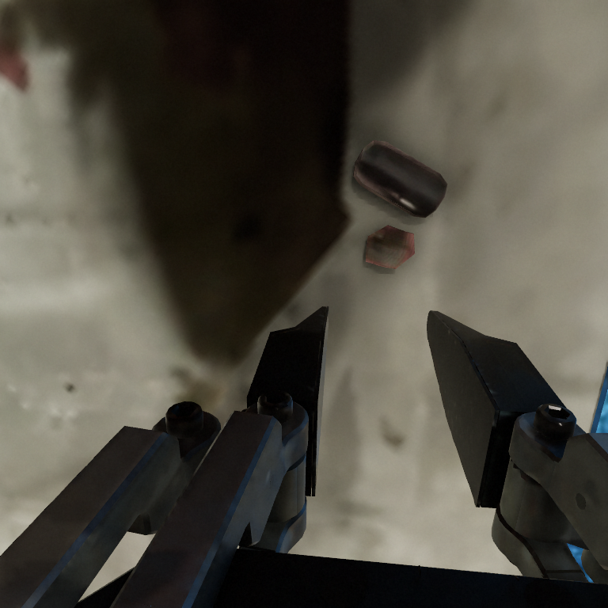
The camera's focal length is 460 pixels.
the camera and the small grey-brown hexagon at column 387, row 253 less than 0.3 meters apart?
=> Yes
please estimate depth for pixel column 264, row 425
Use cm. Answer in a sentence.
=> In camera coordinates, pixel column 264, row 425 has a depth of 5.6 centimeters.
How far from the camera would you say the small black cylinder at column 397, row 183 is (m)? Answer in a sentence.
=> The small black cylinder at column 397, row 183 sits 0.195 meters from the camera.
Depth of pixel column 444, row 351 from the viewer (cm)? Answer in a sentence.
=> Pixel column 444, row 351 lies at roughly 11.0 centimeters from the camera.
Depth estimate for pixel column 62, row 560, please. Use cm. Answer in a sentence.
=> The range from the camera to pixel column 62, row 560 is 3.9 centimeters.
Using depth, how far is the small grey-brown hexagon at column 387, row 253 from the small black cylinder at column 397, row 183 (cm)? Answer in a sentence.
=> The small black cylinder at column 397, row 183 lies at a distance from the small grey-brown hexagon at column 387, row 253 of about 3.2 centimeters.
